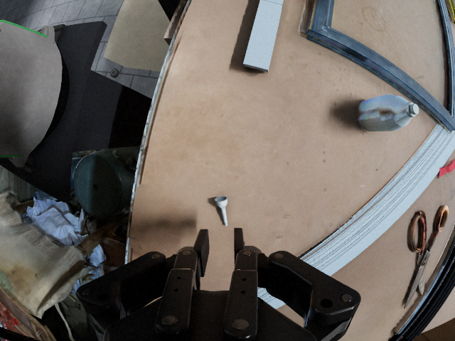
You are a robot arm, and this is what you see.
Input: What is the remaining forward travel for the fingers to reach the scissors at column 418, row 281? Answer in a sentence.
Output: Moving straight along its axis, the tool tip reaches the level of the scissors at column 418, row 281 after 4 cm.
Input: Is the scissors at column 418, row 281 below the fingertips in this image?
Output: Yes.
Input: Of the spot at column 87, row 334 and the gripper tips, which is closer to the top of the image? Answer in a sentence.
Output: The gripper tips are nearer the top of the image than the spot at column 87, row 334.
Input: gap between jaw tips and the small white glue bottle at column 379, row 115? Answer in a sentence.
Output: From the end effector fingertips to the small white glue bottle at column 379, row 115 it is 18 cm.
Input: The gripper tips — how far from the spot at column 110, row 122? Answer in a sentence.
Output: Measured at the fingertips, my distance to the spot at column 110, row 122 is 33 cm.
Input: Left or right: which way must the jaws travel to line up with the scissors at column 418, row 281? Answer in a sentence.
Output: To line up with the scissors at column 418, row 281, the gripper must shift right.
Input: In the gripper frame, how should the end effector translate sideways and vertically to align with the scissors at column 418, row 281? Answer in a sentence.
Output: The alignment correction needed for the scissors at column 418, row 281 in the gripper's own frame is 35 cm right and 15 cm down.
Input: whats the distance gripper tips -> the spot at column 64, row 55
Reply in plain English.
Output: Distance from the fingertips to the spot at column 64, row 55: 29 cm.
